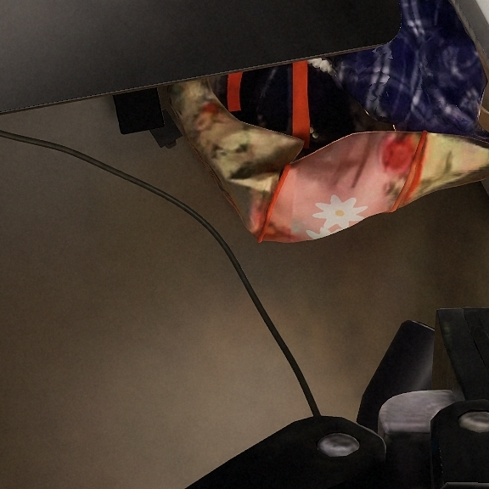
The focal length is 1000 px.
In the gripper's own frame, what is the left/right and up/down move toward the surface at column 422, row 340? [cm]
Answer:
0.6 cm right; 3.5 cm down
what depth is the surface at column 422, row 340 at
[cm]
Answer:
about 26.6 cm
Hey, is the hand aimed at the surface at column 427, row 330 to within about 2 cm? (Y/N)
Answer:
N
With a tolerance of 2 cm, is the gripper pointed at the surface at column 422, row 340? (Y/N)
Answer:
N
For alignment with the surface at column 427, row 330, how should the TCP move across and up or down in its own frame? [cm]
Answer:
0.8 cm right; 3.3 cm down
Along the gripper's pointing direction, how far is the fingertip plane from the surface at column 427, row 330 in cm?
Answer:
about 8.8 cm
